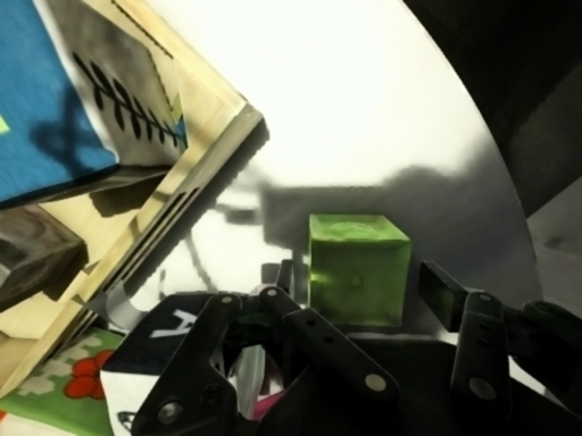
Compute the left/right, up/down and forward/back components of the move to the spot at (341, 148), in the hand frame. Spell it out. zero inches left; three inches up; one inch forward
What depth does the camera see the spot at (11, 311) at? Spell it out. nine inches
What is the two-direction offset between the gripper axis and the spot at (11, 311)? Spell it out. eleven inches left; two inches down
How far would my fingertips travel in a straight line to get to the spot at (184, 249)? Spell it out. five inches
